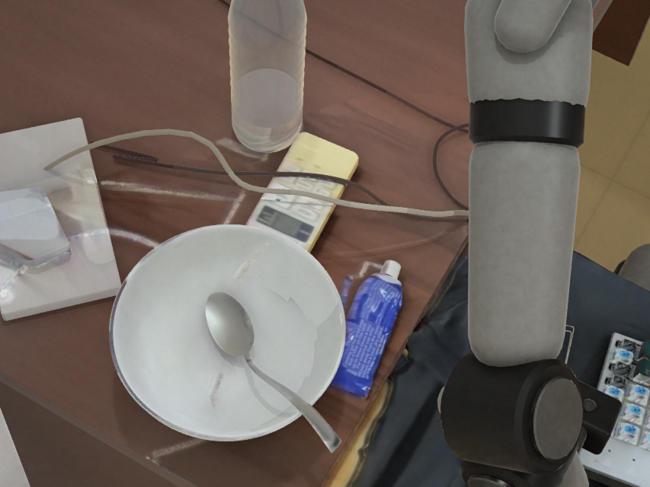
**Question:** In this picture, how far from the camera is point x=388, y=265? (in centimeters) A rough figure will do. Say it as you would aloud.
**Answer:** one hundred four centimetres

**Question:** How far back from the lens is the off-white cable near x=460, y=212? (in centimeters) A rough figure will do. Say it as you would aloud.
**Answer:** one hundred seven centimetres

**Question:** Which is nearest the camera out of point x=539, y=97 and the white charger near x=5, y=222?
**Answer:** point x=539, y=97

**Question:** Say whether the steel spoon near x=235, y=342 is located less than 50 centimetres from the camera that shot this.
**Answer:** no

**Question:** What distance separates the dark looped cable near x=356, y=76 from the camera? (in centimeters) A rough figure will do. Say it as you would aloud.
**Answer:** one hundred fifteen centimetres

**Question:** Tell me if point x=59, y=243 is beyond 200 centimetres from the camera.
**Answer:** no

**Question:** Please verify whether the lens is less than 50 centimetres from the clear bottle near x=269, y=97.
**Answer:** no

